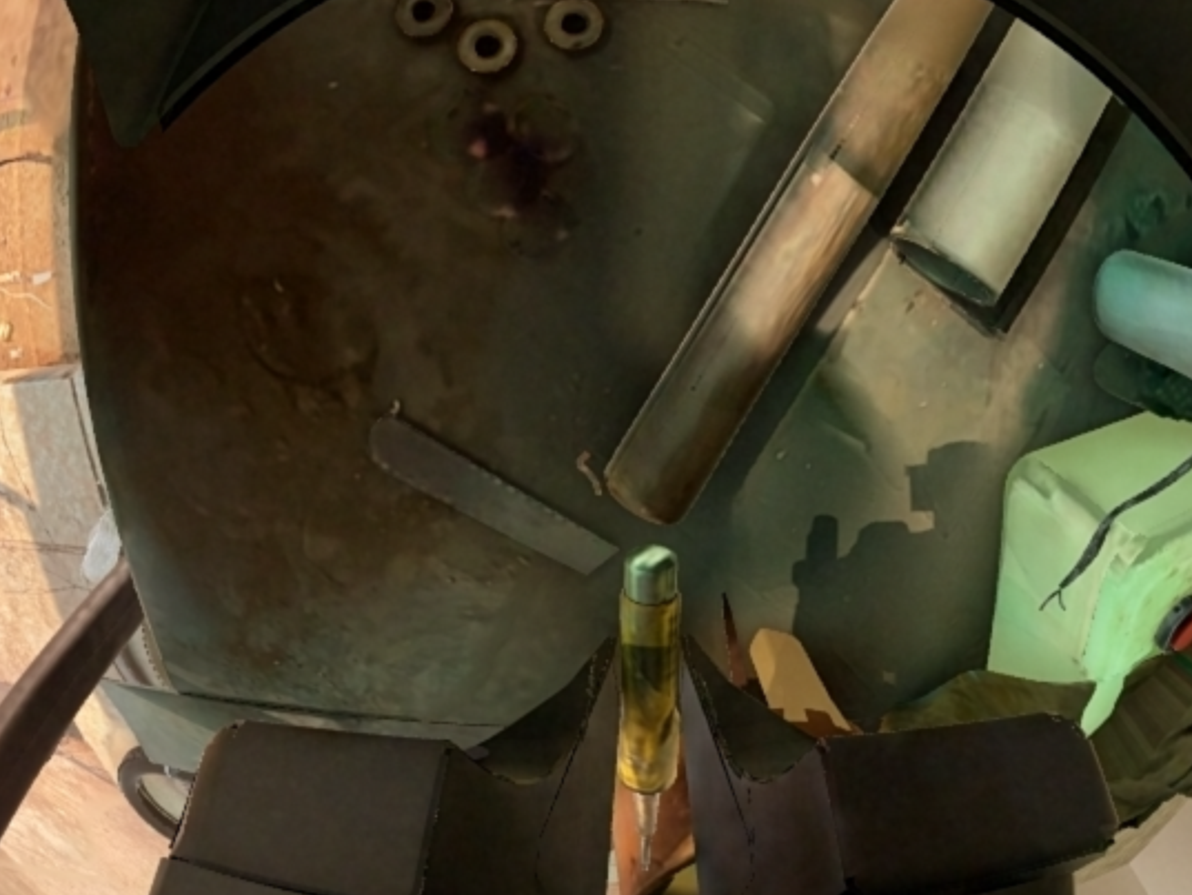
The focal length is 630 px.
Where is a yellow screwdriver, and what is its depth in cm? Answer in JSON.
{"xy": [655, 580], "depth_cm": 12.9}
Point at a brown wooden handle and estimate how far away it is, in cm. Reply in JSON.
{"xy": [833, 194], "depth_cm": 18.1}
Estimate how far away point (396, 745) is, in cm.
3.6
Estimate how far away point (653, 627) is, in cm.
13.3
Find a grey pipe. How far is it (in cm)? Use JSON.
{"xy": [1035, 149], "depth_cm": 16.4}
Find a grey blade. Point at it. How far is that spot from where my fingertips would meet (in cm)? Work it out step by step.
Where the fingertips would meet: pixel (647, 630), depth ≈ 14.4 cm
Grey blade: pixel (489, 503), depth ≈ 25.8 cm
Forward = object depth − fingertip depth = 25.8 − 14.4 = 11.4 cm
Right of the fingertips ≈ -6.6 cm
Down from the fingertips ≈ -3.2 cm
Straight-line distance = √(forward² + right² + down²) = √(11.4² + (-6.6)² + (-3.2)²) = 13.6 cm
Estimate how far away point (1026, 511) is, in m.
0.276
